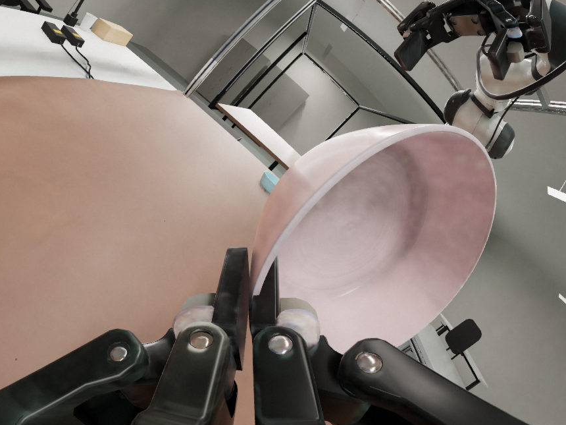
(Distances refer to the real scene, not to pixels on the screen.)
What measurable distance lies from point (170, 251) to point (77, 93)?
0.481m

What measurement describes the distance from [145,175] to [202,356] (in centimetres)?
50.8

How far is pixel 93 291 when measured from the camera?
22.7 centimetres

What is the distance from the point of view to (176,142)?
70.5 centimetres

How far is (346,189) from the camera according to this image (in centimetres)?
11.6

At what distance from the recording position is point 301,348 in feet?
0.162

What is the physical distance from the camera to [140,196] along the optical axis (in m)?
0.415

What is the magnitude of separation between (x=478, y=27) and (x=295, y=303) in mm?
242

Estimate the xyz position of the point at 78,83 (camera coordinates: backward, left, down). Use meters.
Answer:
(-0.470, 0.540, -0.342)

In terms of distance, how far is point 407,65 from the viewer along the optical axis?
0.596ft

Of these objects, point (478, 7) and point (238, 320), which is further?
point (478, 7)

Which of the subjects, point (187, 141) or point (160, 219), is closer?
point (160, 219)

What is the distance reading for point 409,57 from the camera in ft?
0.587

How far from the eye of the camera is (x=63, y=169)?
29.3 cm

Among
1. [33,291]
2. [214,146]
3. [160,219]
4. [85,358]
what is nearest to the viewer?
[85,358]

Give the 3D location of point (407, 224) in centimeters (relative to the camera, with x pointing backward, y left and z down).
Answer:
(-14.0, -7.4, 0.7)

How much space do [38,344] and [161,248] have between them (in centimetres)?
24.5

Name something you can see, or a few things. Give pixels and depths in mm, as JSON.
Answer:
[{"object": "light wooden box", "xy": [119, 35], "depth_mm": 960}]
